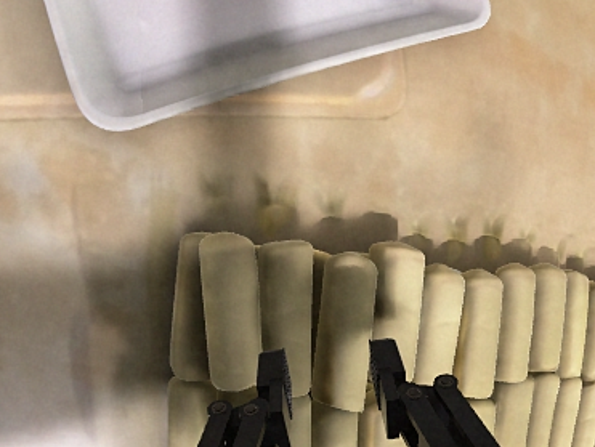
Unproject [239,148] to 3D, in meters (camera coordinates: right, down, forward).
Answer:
(-0.029, -0.037, 0.259)

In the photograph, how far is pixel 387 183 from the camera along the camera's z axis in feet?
0.946

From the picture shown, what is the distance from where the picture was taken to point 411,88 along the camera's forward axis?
11.71 inches

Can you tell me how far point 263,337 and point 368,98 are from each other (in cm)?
14.8

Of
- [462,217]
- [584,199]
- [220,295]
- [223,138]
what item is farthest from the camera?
[584,199]

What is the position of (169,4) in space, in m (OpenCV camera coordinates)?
(-0.066, -0.110, 0.245)

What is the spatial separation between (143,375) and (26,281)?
70 millimetres

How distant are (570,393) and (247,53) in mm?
272

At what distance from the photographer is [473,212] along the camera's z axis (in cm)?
30.9

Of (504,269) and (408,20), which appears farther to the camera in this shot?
(408,20)

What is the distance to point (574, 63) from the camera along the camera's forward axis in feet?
1.168

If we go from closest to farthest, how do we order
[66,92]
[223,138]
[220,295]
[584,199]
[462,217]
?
1. [220,295]
2. [66,92]
3. [223,138]
4. [462,217]
5. [584,199]

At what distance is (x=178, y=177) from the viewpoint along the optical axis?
0.248 meters

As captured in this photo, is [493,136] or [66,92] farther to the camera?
[493,136]

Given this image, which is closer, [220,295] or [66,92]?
[220,295]

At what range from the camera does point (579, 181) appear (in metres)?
0.349

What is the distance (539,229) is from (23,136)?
315mm

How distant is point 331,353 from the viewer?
0.222 m

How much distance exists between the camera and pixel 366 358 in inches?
8.87

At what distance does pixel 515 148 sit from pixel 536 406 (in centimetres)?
16.7

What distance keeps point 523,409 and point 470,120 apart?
0.178 meters

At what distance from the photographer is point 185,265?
22.7 centimetres

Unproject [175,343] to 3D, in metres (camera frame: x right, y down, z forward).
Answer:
(-0.054, 0.053, 0.224)
